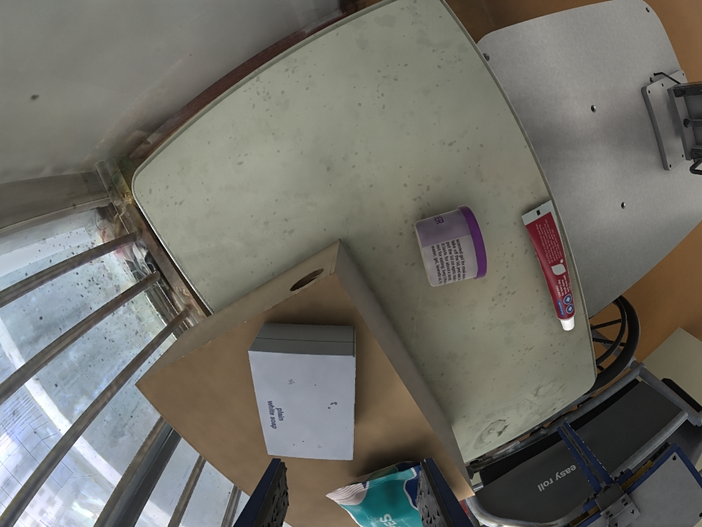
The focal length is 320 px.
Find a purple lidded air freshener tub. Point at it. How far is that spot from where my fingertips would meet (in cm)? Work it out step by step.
Where the fingertips would meet: at (352, 486), depth ≈ 11.8 cm
Purple lidded air freshener tub: at (440, 259), depth ≈ 23.0 cm
Forward = object depth − fingertip depth = 23.0 − 11.8 = 11.2 cm
Right of the fingertips ≈ 6.6 cm
Down from the fingertips ≈ -10.2 cm
Straight-line distance = √(forward² + right² + down²) = √(11.2² + 6.6² + (-10.2)²) = 16.5 cm
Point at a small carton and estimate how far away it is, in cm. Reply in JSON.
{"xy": [317, 388], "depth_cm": 16.5}
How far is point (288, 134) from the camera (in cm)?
25.7
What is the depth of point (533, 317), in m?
0.307
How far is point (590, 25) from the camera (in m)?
0.319
